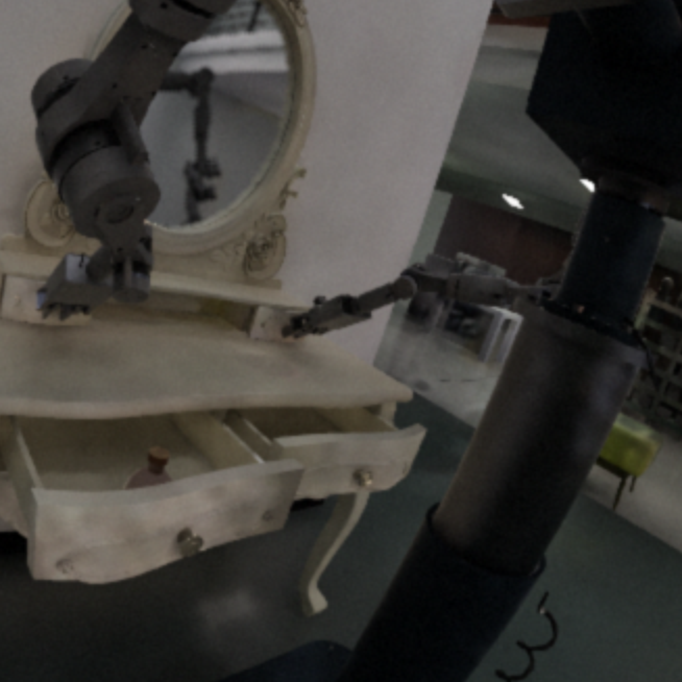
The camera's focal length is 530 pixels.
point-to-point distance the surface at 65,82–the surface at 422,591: 575 mm
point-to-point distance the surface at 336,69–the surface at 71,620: 1558 mm
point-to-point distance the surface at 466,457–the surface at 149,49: 473 mm
